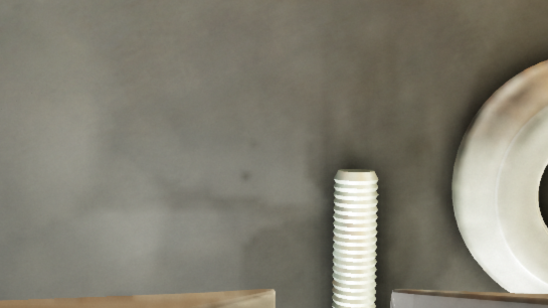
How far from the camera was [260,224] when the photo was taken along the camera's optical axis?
0.133 metres

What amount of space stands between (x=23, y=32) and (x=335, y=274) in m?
0.075

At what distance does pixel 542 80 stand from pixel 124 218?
84 millimetres

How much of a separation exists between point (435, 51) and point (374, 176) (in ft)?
0.087

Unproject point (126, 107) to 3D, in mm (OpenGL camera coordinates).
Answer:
(-29, 9, -130)

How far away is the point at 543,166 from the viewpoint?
0.390 feet

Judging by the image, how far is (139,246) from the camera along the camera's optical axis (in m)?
0.134

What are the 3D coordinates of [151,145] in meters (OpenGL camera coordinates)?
(-0.024, 0.002, -0.131)

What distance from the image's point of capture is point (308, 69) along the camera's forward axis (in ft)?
0.420

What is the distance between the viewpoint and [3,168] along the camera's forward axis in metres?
0.133

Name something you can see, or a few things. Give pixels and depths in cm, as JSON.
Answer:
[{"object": "hex bolt", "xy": [350, 205], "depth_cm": 12.3}]

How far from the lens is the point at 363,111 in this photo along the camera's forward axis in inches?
5.07

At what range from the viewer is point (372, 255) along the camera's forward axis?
125mm

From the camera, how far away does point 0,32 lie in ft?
0.423
